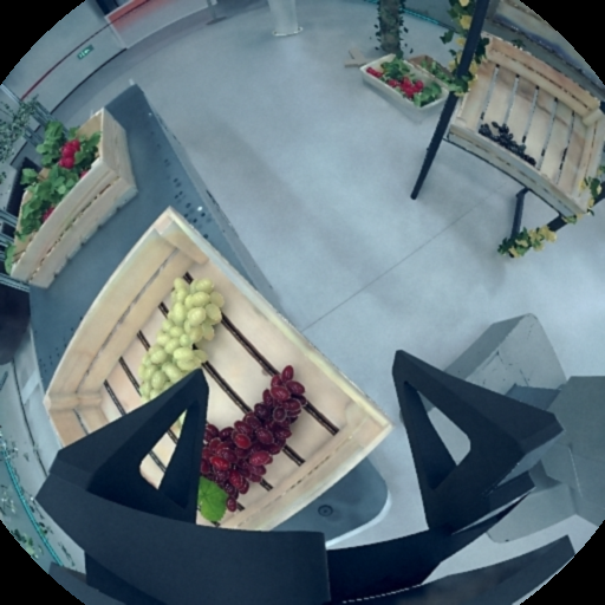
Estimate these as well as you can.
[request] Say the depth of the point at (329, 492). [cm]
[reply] 32.5 centimeters
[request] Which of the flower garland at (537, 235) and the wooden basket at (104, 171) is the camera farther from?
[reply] The flower garland
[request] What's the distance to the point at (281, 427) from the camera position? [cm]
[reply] 32.2 centimeters
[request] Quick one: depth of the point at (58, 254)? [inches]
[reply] 18.0 inches
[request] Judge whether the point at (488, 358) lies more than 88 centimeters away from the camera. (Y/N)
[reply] N
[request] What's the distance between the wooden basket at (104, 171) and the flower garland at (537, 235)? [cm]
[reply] 125.9 centimeters
